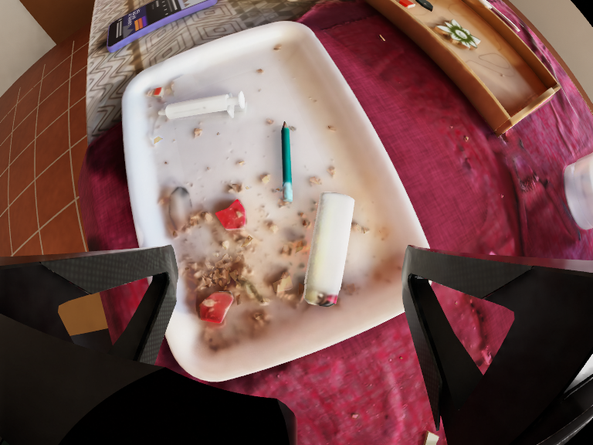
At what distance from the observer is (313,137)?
208 millimetres

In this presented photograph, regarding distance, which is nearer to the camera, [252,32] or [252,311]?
[252,311]

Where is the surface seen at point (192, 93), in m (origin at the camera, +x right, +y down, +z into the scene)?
(-0.097, -0.121, 0.220)

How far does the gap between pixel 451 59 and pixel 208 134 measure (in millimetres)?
257

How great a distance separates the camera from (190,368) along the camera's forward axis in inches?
6.21

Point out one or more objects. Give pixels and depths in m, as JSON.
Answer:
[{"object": "purple phone", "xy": [131, 21], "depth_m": 0.248}, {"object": "red chip", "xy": [218, 301], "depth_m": 0.176}, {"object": "green pencil", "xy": [286, 194], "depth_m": 0.190}, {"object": "plastic syringe", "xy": [194, 104], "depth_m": 0.197}]

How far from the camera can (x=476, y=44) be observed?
234mm

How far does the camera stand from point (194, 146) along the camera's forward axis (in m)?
0.208

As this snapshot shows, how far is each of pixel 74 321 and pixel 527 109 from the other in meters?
0.899

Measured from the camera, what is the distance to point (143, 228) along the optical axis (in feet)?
0.585

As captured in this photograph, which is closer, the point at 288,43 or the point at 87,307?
the point at 288,43

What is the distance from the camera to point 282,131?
0.202 metres

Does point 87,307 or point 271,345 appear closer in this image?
point 271,345

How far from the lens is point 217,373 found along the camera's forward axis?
15.8 cm

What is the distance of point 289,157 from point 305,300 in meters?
0.105

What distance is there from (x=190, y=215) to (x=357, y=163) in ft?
0.436

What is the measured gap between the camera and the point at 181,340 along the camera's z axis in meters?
0.163

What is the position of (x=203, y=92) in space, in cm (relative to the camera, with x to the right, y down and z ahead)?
(-8.6, -12.1, 21.9)
